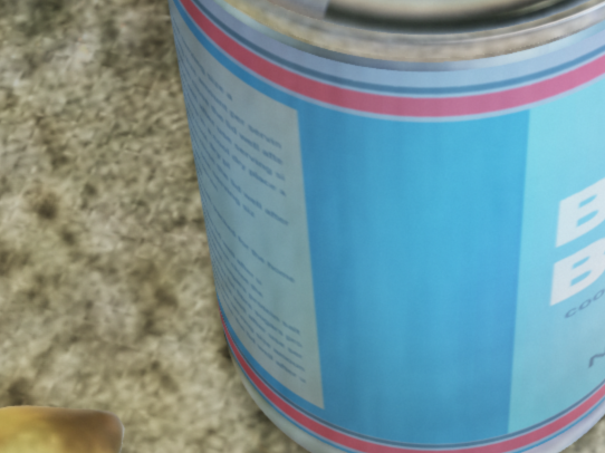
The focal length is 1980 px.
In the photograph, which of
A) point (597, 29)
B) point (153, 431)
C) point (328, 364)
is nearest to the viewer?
point (597, 29)

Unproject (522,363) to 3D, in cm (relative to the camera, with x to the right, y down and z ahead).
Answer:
(3.2, 2.0, 29.2)

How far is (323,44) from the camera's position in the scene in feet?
0.760

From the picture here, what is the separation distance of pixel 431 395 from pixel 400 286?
30 mm

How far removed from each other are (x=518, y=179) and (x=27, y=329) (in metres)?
0.120

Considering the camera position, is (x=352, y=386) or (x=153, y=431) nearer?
(x=352, y=386)

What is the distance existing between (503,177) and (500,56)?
0.079 feet

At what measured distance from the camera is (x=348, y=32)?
229mm

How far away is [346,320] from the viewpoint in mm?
283

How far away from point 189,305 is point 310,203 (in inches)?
3.40

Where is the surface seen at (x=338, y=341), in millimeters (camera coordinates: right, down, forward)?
(5, 17, 289)

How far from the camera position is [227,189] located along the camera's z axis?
0.278 meters

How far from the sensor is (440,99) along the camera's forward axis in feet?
0.780

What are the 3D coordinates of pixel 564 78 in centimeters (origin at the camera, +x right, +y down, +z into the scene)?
(3.1, -1.8, 24.0)

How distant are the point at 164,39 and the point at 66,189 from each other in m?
0.038

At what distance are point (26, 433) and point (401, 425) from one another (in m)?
0.057

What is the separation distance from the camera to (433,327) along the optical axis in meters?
0.280

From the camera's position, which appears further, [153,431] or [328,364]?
[153,431]

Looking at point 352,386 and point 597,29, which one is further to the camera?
point 352,386

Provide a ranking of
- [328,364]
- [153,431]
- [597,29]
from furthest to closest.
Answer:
[153,431], [328,364], [597,29]

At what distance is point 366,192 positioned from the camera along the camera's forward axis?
255mm

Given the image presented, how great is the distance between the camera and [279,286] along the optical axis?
0.938 feet

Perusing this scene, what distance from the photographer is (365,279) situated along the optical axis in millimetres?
272
